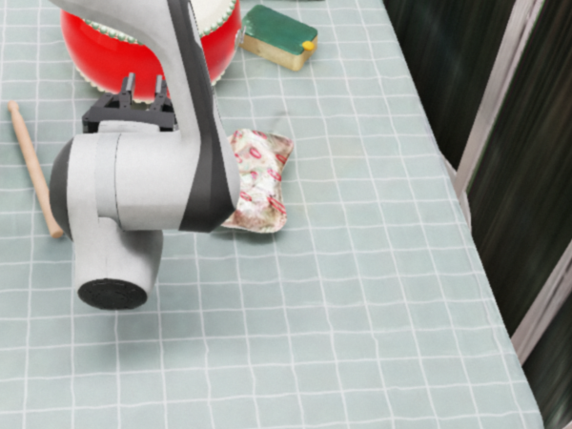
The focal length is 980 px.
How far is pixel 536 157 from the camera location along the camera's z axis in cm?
170.9

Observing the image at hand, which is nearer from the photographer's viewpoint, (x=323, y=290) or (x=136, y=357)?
(x=136, y=357)

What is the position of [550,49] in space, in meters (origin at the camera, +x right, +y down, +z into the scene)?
(0.459, -0.287, 1.709)

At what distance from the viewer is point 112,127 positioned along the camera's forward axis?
1.019 metres

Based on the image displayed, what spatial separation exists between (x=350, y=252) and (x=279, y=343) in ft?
0.543

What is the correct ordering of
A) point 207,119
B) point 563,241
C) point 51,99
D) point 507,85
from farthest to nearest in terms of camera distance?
point 507,85
point 563,241
point 51,99
point 207,119

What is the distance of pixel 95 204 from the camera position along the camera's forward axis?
0.920 meters

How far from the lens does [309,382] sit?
1.069 m

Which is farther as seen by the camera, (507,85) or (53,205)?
(507,85)

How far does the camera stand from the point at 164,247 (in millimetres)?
1169

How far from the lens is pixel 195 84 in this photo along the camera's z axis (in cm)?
88.1

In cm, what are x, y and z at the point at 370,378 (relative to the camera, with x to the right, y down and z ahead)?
(9.4, 18.3, 108.2)

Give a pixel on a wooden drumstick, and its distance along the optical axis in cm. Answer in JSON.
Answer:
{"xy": [57, 234], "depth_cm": 114.6}

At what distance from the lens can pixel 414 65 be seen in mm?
2285

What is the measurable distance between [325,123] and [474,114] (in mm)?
807

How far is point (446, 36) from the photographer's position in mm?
2108

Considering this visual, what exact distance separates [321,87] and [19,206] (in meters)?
0.458

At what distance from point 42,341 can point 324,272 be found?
1.115 ft
